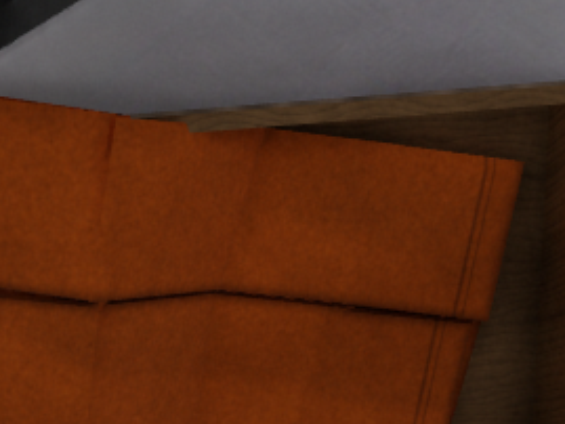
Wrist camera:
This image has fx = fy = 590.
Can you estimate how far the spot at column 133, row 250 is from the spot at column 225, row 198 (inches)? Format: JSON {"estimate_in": 2}
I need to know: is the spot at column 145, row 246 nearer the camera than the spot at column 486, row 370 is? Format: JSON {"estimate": true}
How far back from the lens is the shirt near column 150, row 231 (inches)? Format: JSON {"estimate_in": 10}
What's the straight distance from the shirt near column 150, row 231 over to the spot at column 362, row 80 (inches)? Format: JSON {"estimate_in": 5}
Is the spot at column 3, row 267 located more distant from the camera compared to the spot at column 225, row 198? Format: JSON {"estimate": false}
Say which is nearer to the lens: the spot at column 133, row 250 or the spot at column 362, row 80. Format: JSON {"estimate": "spot at column 133, row 250"}
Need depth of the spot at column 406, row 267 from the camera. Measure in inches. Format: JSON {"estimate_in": 12}
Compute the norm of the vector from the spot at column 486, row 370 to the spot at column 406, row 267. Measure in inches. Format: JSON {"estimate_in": 3}
